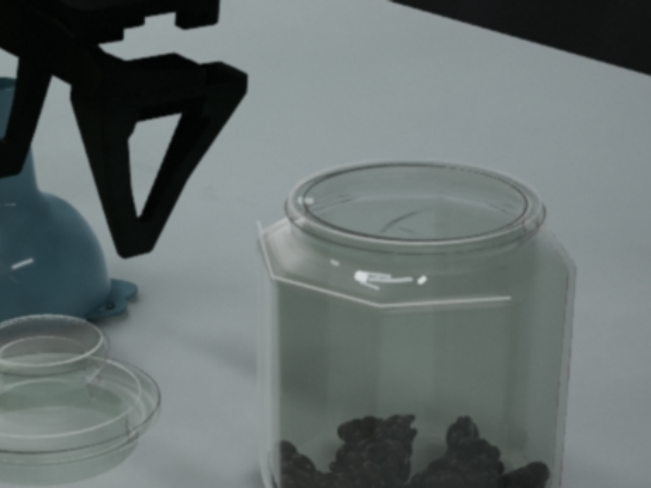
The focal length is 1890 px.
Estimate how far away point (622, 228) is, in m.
1.03
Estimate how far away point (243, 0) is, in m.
1.50
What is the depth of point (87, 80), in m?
0.66
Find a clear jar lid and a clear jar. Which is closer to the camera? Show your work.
Clear jar lid: pixel (17, 411), depth ≈ 76.5 cm
Clear jar: pixel (456, 307), depth ≈ 65.6 cm
Comparison: 65.6 < 76.5
Closer: clear jar
